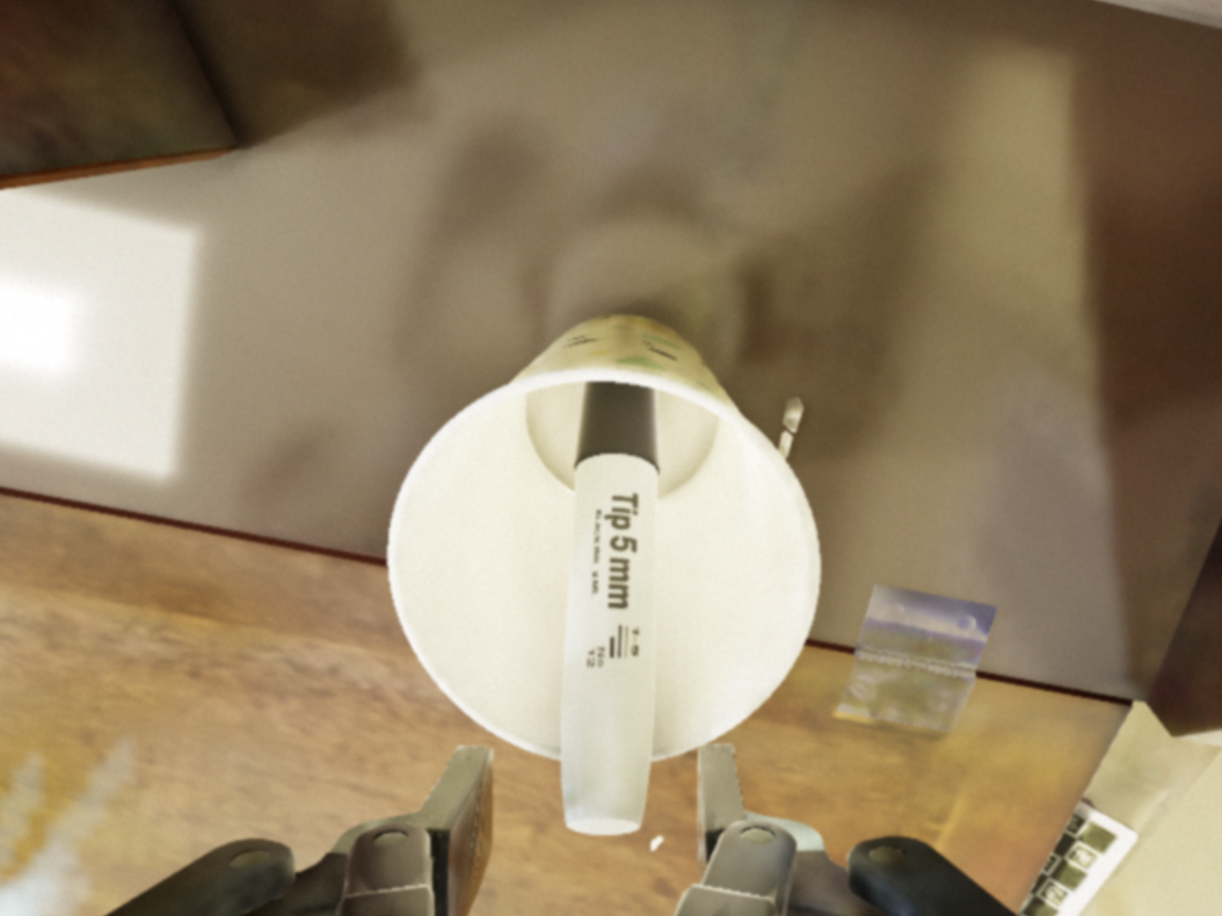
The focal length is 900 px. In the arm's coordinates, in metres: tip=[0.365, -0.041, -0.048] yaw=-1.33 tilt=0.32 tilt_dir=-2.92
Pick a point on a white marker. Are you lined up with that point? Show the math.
White marker: at (621, 559)
Where the gripper would land: (604, 735)
Gap right in the image ≈ 0.003 m
Gap up in the image ≈ 0.030 m
Image right, in the arm's axes = (cos(yaw), sin(yaw)) = (cos(-1.33), sin(-1.33)) = (0.238, -0.971)
Image up, in the arm's axes = (-sin(yaw), cos(yaw)) = (0.971, 0.238)
Move = gap right × image right + gap up × image up = 0.003 × (0.238, -0.971) + 0.030 × (0.971, 0.238) = (0.030, 0.004) m
Goal = tip + move = (0.365, -0.041) + (0.030, 0.004) = (0.395, -0.037) m
Distance to move = √(0.030² + 0.004²) = 0.030 m
Lined up (within 0.02 m)? 0.030 ≥ 0.02, so no
